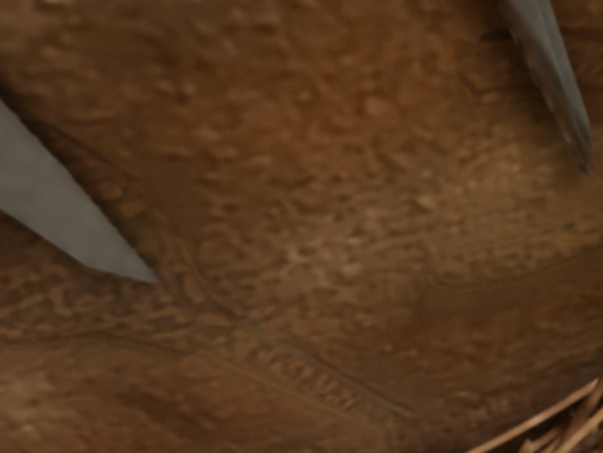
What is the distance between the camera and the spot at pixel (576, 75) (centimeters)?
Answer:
21.4 centimeters
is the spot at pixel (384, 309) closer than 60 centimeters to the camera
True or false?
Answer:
true
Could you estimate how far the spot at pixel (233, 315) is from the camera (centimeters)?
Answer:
24.9 centimeters
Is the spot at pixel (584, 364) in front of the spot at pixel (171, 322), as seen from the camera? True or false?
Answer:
false
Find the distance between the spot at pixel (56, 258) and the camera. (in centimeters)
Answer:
22.6 centimeters
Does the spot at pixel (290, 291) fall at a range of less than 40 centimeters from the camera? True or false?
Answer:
true
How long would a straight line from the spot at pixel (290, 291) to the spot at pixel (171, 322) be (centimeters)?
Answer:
3.1 centimeters
